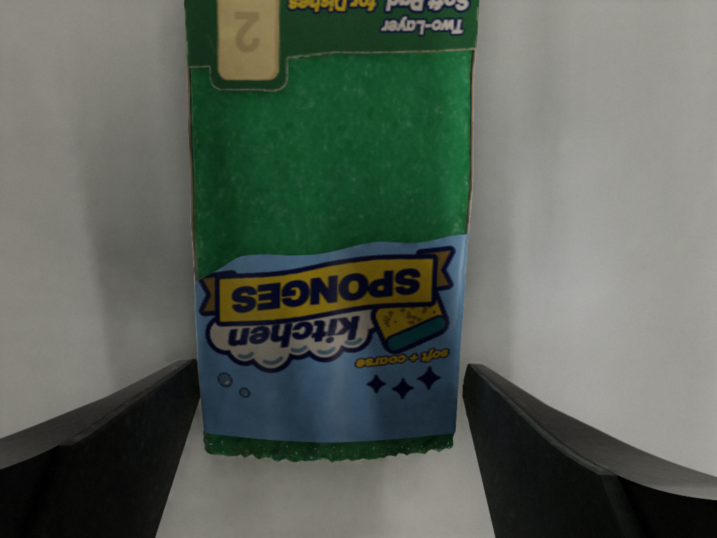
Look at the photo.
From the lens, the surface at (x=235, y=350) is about 0.116 m away.
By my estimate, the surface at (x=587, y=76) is 0.155 m from the camera.
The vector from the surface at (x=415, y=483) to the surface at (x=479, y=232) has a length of 0.098 m.
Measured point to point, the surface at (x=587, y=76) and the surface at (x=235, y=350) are 0.143 m apart.
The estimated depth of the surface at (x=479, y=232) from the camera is 0.162 m.
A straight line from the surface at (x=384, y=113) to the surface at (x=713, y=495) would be 0.092 m long.
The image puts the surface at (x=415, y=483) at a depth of 0.176 m.
